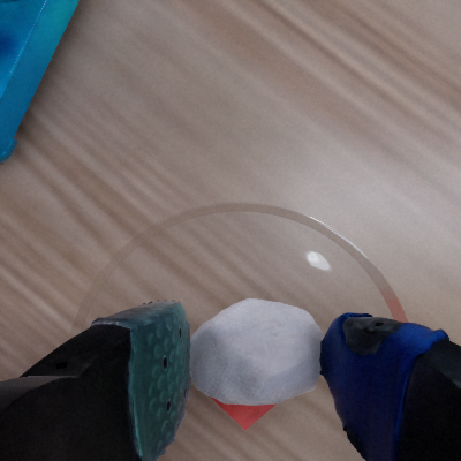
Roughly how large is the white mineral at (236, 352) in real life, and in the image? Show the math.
Actual span ≈ 2.7 cm
Endpoints: (190, 352), (320, 352)
Span in the image = 320 − 190 = 130 px
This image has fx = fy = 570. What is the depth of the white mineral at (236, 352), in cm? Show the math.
Depth = focal length × actual span ÷ span in the image = 570 × 2.7 ÷ 130 = 11.8 cm
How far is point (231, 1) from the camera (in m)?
0.178
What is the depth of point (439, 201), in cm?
17.1
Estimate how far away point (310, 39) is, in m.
0.177
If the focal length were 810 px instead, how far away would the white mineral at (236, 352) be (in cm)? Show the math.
Depth = focal length × actual span ÷ span in the image = 810 × 2.7 ÷ 130 = 16.8 cm
